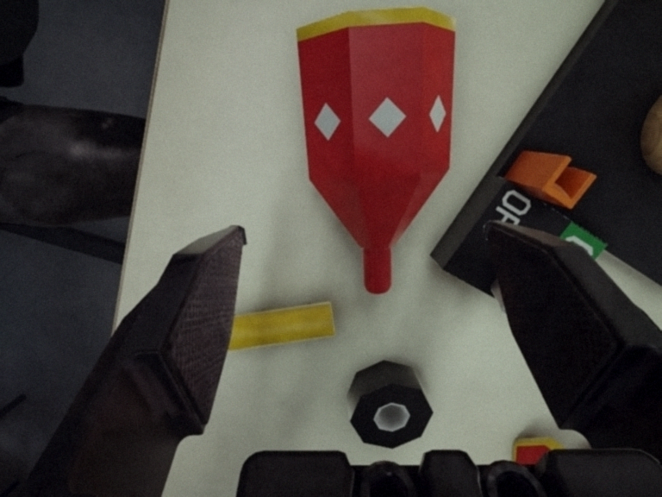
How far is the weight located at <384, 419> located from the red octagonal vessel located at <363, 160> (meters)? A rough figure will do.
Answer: Around 0.16 meters
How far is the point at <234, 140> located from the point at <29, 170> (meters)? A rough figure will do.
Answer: Around 0.19 meters
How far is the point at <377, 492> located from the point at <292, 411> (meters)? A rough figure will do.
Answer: Around 0.21 meters
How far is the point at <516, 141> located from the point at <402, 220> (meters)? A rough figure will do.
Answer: Around 0.07 meters
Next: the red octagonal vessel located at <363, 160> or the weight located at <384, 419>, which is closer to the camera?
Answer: The red octagonal vessel
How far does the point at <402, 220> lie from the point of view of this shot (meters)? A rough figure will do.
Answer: Around 0.14 meters
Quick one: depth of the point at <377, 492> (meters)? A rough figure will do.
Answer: Around 0.03 meters
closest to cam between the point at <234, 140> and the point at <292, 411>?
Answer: The point at <234, 140>
